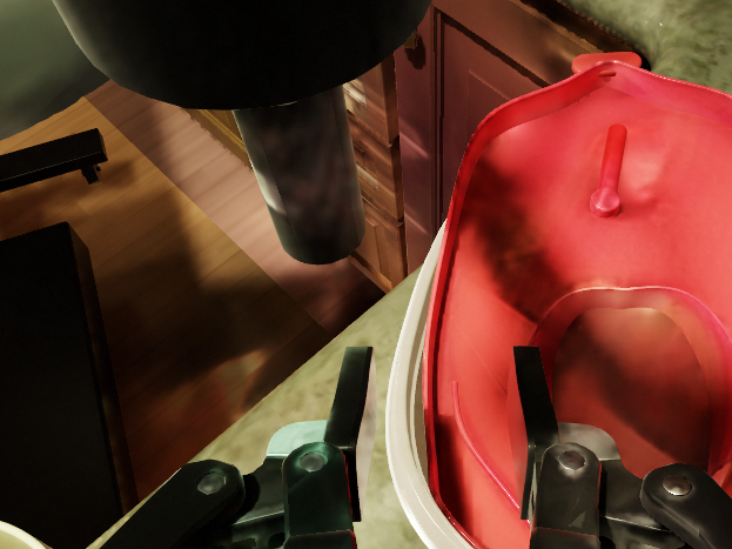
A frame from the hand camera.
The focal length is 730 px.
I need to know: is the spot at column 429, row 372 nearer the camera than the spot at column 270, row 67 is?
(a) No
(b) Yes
(a)
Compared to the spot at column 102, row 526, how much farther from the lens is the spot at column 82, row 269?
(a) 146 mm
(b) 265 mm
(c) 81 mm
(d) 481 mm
(b)
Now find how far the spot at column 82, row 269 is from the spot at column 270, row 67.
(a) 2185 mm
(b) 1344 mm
(b)
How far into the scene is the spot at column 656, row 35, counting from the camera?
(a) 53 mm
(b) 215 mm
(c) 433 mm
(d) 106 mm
(c)
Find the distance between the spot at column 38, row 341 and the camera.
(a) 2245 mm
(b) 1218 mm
(b)
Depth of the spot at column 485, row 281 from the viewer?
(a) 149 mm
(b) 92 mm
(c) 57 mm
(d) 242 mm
(d)
